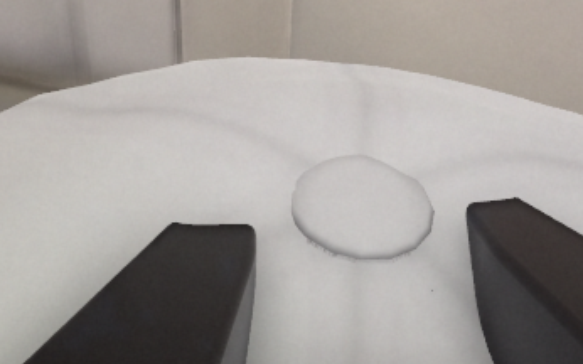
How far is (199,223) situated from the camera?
69 mm

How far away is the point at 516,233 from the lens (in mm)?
68

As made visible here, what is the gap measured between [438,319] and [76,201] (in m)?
0.029

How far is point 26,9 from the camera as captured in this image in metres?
0.560

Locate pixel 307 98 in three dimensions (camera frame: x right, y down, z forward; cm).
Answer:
(0.1, -0.8, 8.4)

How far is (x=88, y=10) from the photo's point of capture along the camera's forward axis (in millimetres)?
543

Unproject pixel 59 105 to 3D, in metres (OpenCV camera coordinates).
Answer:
(-0.023, -0.007, 0.089)

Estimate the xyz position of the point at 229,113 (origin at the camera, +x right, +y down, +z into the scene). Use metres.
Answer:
(-0.005, -0.006, 0.078)

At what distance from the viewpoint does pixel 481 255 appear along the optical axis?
69mm

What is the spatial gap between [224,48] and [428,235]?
0.469m

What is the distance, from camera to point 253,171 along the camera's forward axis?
0.072 m

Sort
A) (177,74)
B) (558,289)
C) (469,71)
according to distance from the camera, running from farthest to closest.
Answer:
1. (469,71)
2. (177,74)
3. (558,289)

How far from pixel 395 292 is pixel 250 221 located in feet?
0.039

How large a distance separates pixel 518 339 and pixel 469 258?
11 millimetres

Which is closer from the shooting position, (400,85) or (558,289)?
(558,289)

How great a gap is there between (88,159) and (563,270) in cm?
3.8

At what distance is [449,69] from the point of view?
50.1 cm

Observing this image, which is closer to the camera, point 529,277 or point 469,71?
point 529,277

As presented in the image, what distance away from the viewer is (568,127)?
0.096 meters

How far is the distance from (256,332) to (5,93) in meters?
0.506

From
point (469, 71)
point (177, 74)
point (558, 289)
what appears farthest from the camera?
point (469, 71)

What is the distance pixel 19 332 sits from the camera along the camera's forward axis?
66mm
